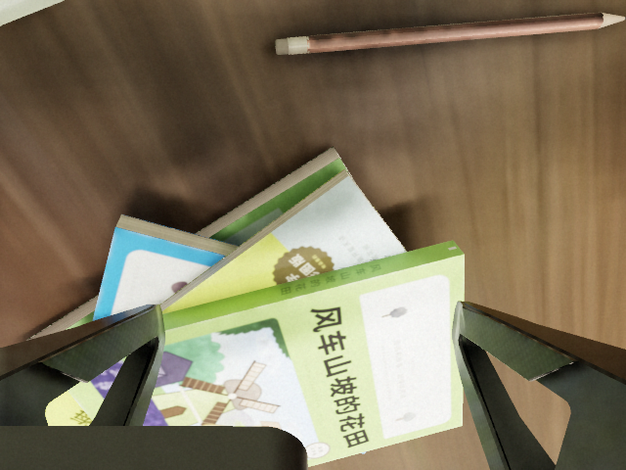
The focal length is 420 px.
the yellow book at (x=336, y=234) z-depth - 21.0 cm
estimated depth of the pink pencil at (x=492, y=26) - 20.7 cm
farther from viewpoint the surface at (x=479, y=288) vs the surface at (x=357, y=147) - the surface at (x=479, y=288)
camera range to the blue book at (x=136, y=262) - 21.1 cm
